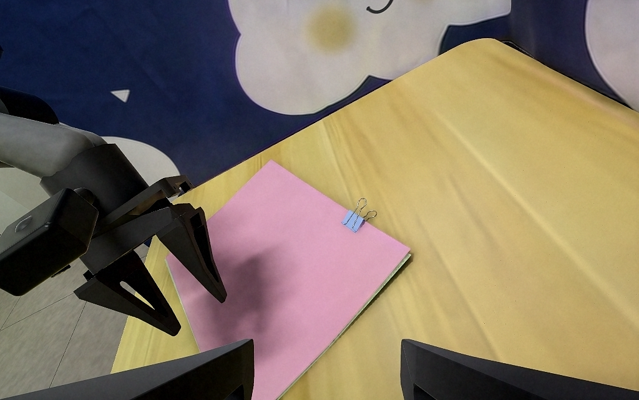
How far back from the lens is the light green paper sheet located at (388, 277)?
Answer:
12.1 inches.
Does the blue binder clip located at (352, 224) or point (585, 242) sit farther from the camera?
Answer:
The blue binder clip located at (352, 224).
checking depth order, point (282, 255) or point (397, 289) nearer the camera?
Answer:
Point (397, 289).
